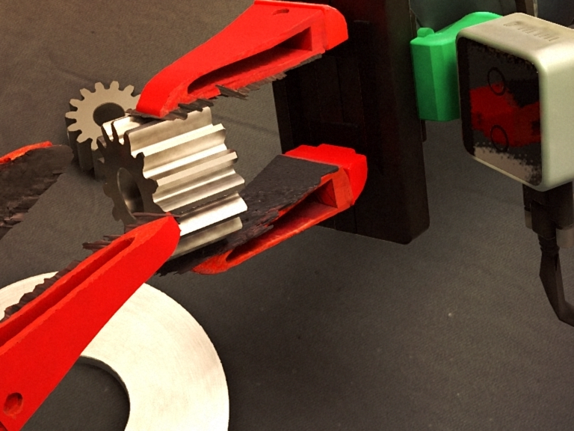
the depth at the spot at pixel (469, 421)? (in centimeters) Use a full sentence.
Measured from the camera, the spot at pixel (469, 421) is 54.3cm away.

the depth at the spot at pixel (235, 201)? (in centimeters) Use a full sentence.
Measured from the camera, the spot at pixel (235, 201) is 33.8cm away.

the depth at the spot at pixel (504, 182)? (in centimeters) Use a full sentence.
Measured from the camera, the spot at pixel (504, 182) is 61.1cm away.

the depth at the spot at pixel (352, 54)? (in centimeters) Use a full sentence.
Measured from the camera, the spot at pixel (352, 54) is 38.5cm away.

